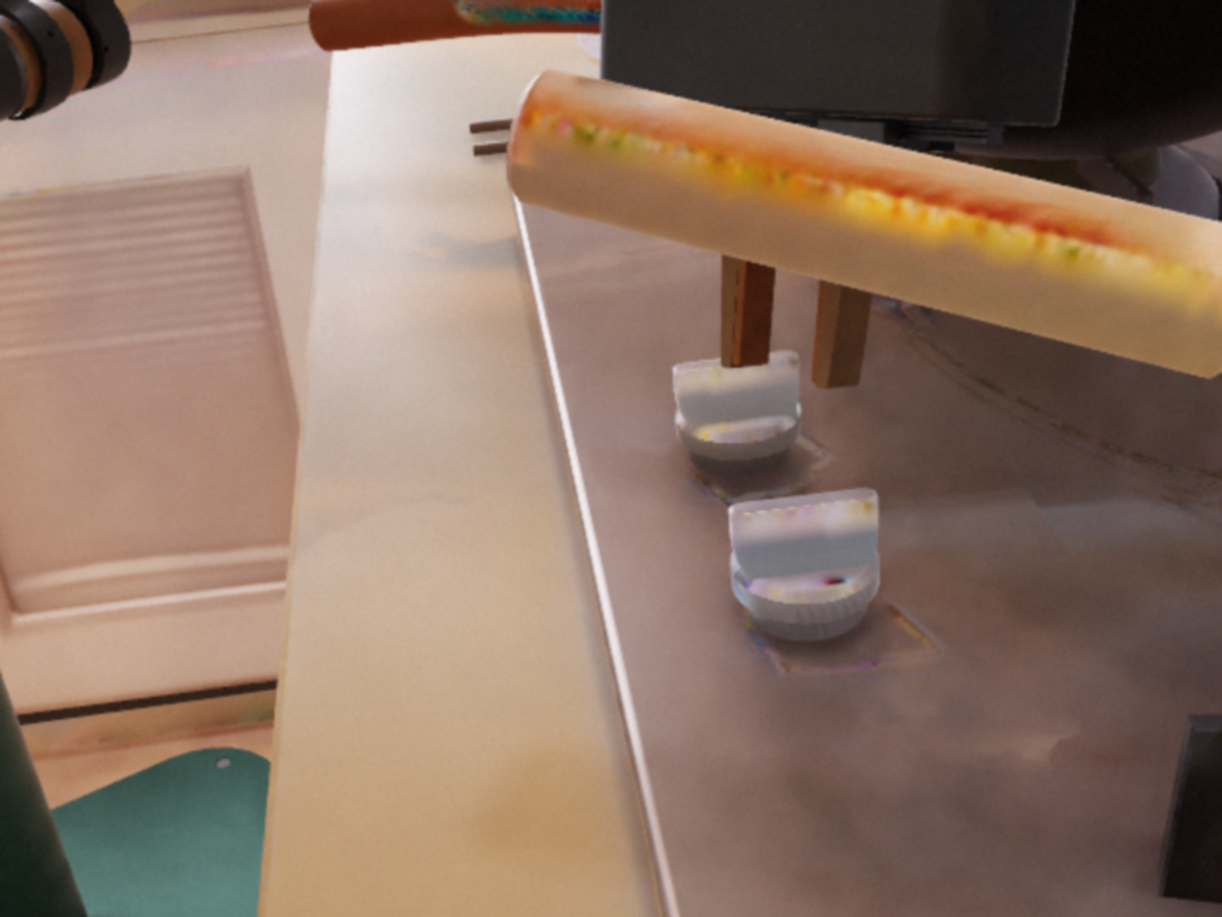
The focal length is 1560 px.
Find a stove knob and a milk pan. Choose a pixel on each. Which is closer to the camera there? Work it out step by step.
Stove knob: at (789, 562), depth ≈ 43.7 cm
Milk pan: at (1118, 269), depth ≈ 30.1 cm
Comparison: 30.1 < 43.7
Closer: milk pan
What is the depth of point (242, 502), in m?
1.561
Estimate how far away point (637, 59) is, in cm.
45.0
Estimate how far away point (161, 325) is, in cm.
145.6
